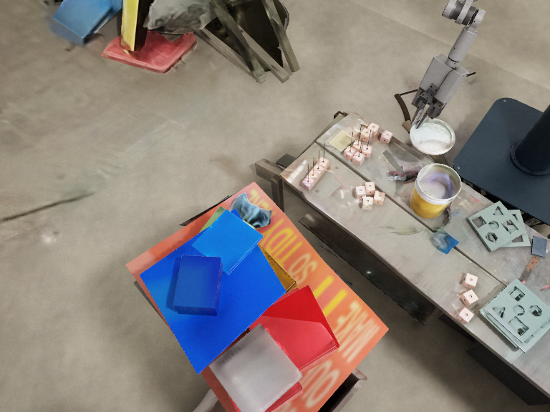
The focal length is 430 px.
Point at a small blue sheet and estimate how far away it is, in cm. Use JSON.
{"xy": [438, 237], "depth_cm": 128.4}
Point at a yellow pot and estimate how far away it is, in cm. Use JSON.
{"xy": [442, 184], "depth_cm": 131.7}
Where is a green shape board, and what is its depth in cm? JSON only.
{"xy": [486, 214], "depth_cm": 129.7}
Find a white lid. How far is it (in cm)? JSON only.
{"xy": [433, 142], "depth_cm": 129.7}
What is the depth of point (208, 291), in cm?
93.5
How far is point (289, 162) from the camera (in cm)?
215.1
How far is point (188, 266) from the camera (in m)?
0.968
